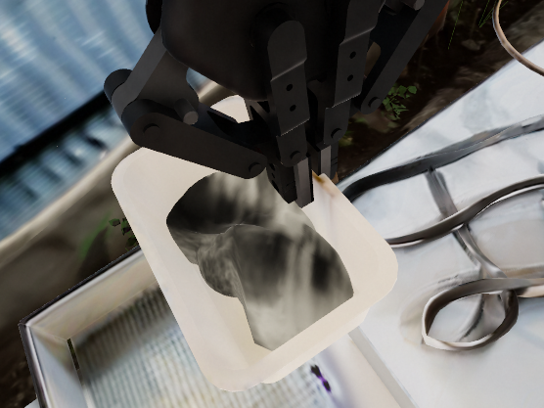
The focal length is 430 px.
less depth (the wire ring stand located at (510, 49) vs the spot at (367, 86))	the spot at (367, 86)
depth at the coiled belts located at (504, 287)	362 millimetres
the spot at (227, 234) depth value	217 millimetres
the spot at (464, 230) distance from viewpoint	409 millimetres
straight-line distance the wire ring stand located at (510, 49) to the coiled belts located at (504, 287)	195 millimetres
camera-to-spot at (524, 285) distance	356 millimetres
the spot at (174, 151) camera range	133 millimetres
